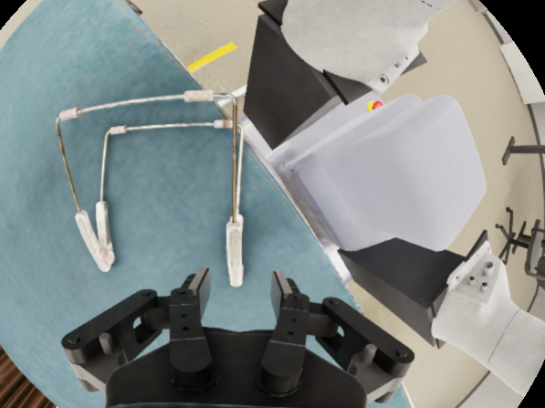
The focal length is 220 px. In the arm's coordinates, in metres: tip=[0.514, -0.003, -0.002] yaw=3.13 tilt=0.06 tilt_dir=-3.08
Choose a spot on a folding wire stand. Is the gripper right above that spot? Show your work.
Folding wire stand: pixel (235, 260)
Spot straight below the gripper: (238, 262)
Error right in the image ≈ -0.003 m
Error up in the image ≈ 0.003 m
Image right, in the arm's axes = (cos(yaw), sin(yaw)) = (cos(3.13), sin(3.13)) = (-1.000, 0.012)
Image up, in the arm's axes = (-sin(yaw), cos(yaw)) = (-0.012, -1.000)
Move = error right · image right + error up · image up = -0.003 · (-1.000, 0.012) + 0.003 · (-0.012, -1.000) = (0.003, -0.003) m
Target = tip + move = (0.514, -0.003) + (0.003, -0.003) = (0.517, -0.006) m
Distance to move = √(0.003² + (-0.003)²) = 0.004 m
Lined up (within 0.02 m)? 0.004 < 0.02, so yes
